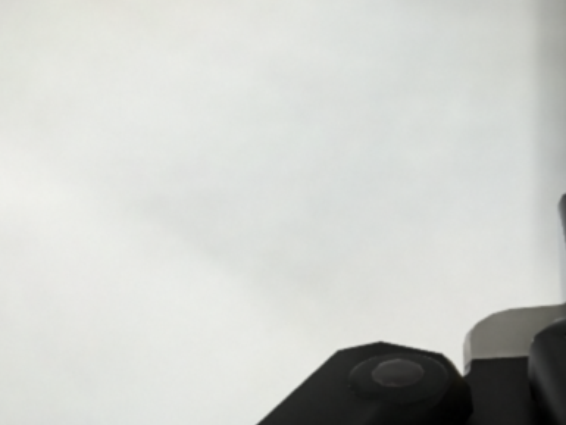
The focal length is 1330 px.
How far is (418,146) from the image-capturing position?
267mm

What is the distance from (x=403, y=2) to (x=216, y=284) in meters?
0.073

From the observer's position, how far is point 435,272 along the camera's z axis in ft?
0.910

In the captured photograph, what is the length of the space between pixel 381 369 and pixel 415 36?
15.1 cm

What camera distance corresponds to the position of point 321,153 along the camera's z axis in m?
0.270

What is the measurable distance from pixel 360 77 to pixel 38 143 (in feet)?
0.222

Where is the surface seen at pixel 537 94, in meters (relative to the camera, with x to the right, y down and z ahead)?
(0.050, -0.023, 0.259)

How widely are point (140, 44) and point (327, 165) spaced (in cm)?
4.4

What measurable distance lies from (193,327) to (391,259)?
0.046 metres

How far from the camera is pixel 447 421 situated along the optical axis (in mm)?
112

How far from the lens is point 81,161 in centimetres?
27.7

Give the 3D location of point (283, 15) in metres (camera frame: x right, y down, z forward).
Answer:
(0.000, -0.038, 0.259)

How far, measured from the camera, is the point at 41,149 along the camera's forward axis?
0.908 ft

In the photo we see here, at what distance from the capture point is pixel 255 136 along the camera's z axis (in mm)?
270

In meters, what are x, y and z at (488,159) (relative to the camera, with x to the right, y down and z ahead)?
(0.041, -0.011, 0.266)

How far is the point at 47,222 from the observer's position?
11.15 inches

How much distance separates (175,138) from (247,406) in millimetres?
64

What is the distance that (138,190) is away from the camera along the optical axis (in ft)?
0.912
